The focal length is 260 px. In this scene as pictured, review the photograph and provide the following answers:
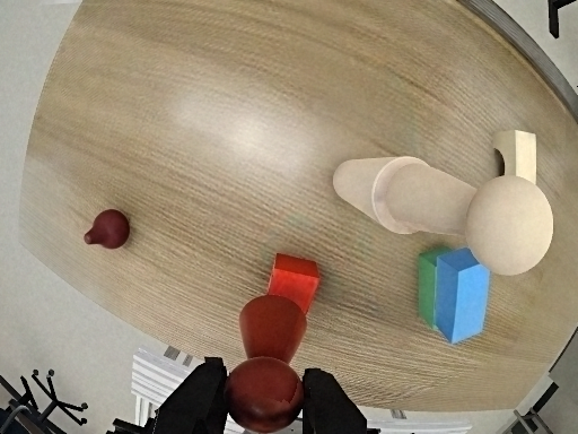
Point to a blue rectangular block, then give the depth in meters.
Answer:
(453, 289), 0.137 meters

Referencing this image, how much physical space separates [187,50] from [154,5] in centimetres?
6.7

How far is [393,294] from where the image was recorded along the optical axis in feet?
0.640

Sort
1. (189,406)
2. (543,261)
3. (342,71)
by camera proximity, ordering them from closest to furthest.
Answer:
(189,406), (342,71), (543,261)

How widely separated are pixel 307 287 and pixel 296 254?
1.29 inches

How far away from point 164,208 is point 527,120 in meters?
0.335

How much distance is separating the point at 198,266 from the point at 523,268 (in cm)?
19.6

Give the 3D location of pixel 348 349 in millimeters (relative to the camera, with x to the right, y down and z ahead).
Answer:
(52, 117, 206)

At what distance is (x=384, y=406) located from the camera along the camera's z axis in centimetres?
22.5

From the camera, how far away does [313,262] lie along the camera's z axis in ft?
0.608

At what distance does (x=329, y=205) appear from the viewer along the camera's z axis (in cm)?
18.1

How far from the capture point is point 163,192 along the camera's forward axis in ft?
0.592

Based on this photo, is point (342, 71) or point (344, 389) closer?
point (342, 71)

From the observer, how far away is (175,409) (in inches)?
2.41

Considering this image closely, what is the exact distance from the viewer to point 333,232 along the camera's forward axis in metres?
0.185

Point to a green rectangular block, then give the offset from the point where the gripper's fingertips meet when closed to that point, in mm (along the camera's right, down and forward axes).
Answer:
(429,261), offset (112, -36, 75)

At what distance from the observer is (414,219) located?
0.074m

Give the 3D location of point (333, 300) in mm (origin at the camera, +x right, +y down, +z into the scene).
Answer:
(35, 65, 196)

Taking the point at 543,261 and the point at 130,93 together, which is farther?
the point at 543,261
